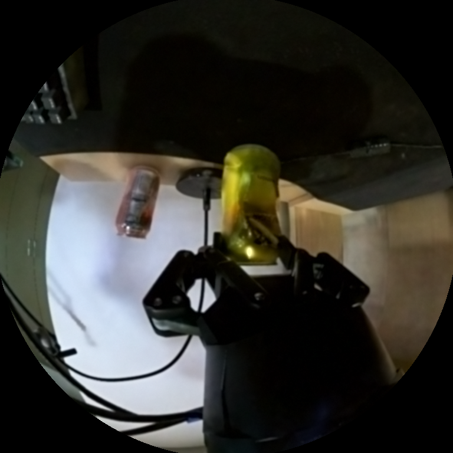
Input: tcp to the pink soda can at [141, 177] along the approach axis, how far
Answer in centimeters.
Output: 8.9
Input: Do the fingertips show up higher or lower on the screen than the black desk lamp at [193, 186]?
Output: lower
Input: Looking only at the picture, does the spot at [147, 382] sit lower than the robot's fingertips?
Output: yes
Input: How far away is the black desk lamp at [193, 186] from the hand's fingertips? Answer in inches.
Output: 6.6
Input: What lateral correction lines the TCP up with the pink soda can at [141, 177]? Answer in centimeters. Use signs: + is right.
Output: -15.7
